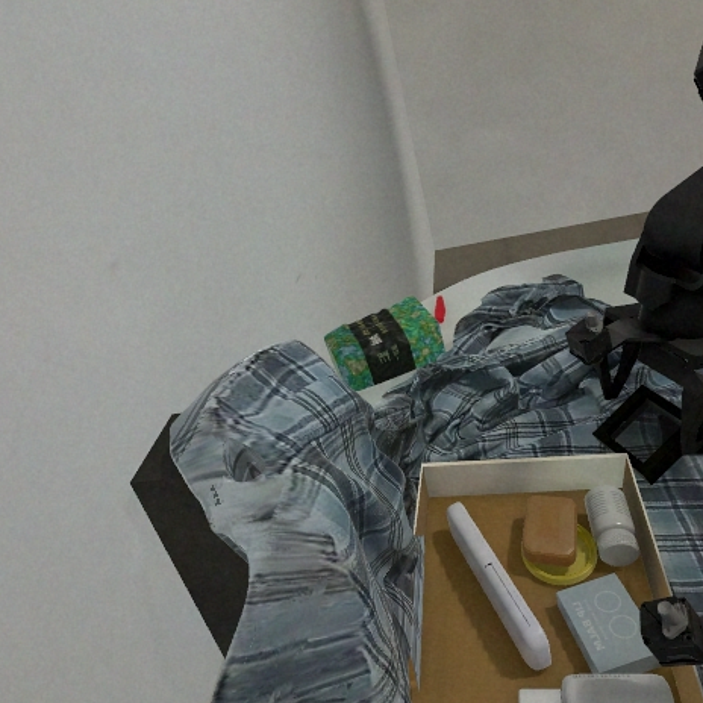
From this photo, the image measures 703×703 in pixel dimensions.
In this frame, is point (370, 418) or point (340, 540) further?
point (370, 418)

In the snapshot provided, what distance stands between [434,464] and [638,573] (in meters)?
0.190

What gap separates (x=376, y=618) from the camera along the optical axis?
309 mm

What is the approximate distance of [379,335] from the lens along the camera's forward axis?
0.747 m

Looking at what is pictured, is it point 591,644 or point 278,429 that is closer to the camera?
point 278,429

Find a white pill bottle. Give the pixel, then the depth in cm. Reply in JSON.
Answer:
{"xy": [609, 514], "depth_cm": 45.1}

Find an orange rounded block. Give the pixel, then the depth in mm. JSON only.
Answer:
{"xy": [555, 544], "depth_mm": 450}

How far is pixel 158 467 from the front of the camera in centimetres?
39.1

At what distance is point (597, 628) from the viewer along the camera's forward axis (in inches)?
15.58

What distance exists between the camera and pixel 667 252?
1.450ft

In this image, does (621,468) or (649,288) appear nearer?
(649,288)

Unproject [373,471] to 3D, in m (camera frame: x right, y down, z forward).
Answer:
(0.016, 0.087, 0.413)

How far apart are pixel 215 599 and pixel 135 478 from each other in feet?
0.379

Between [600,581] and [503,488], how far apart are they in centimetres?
12.7

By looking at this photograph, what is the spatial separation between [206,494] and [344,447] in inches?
3.55

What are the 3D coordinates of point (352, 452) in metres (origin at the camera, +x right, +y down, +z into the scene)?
(0.001, 0.068, 0.384)

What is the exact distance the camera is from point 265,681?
32.0cm

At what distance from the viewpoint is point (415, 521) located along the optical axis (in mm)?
487

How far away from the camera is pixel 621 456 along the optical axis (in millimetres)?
489

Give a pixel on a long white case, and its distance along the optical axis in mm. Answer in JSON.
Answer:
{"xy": [523, 620], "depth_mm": 393}
